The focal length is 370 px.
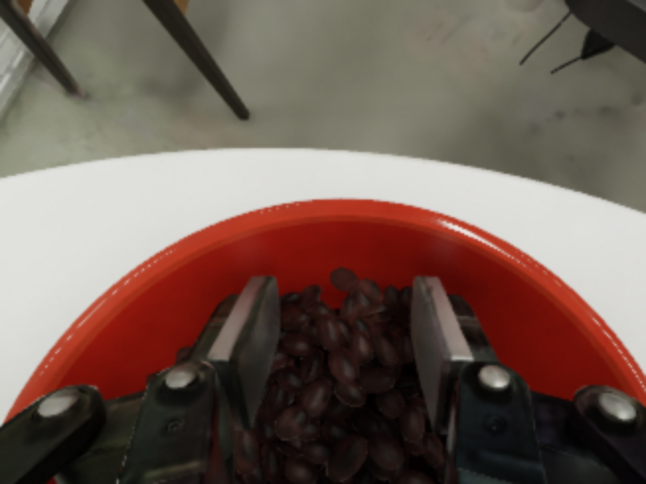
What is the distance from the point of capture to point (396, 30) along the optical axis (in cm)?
103.7

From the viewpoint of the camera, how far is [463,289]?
0.109m

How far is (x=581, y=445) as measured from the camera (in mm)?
57

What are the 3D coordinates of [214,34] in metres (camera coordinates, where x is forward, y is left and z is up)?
(1.072, 0.286, 0.582)

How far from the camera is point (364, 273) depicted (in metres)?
0.120

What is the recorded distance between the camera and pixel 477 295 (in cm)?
10.7

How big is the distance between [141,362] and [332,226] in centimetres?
6.7

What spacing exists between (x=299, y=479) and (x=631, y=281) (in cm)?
14.7

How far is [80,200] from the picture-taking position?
0.537ft

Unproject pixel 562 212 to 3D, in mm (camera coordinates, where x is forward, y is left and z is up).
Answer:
(147, -103, 13)

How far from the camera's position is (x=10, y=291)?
15.7cm

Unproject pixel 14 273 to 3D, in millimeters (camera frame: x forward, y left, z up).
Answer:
(159, 118, -12)

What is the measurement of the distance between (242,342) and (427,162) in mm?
113

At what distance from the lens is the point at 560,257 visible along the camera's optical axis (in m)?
0.144

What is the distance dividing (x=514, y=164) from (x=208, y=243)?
101.7 cm

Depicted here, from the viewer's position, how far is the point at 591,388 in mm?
61
